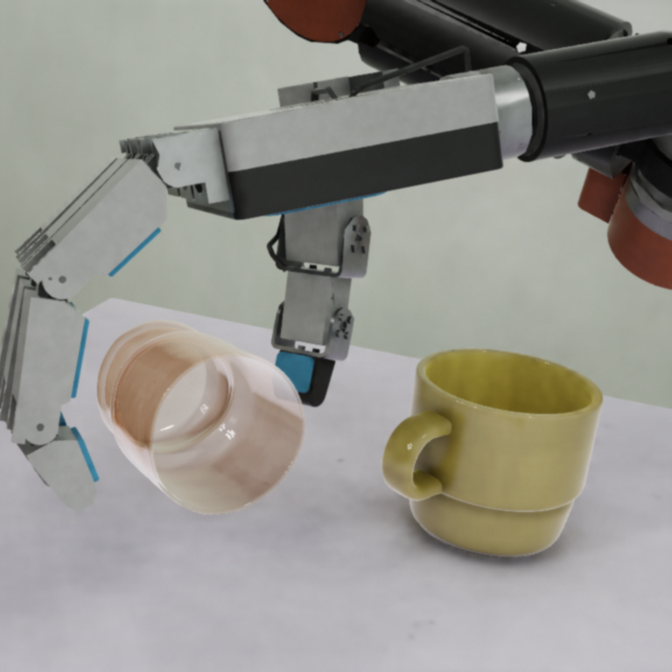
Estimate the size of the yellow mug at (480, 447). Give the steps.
Actual span ≈ 9.0 cm
Opposite edges: (402, 421), (585, 482)
Apparent span = sqrt((585 - 402)^2 + (482 - 421)^2) = 193 px
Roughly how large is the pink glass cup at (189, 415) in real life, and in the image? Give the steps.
Actual span ≈ 11.0 cm
Opposite edges: (98, 370), (292, 467)
Apparent span = sqrt((292 - 98)^2 + (467 - 370)^2) = 217 px
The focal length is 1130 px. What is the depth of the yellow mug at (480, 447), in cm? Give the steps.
Distance = focal length * actual span / apparent span = 1130 * 9.0 / 193 = 52.7 cm
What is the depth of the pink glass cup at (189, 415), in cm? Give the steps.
Distance = focal length * actual span / apparent span = 1130 * 11.0 / 217 = 57.3 cm
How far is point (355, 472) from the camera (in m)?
0.59
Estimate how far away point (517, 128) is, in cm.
48.4
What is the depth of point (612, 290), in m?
1.07
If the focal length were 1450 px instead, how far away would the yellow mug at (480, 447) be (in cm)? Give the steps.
Distance = focal length * actual span / apparent span = 1450 * 9.0 / 193 = 67.6 cm
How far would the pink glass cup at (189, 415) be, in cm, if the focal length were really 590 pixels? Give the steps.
Distance = focal length * actual span / apparent span = 590 * 11.0 / 217 = 29.9 cm
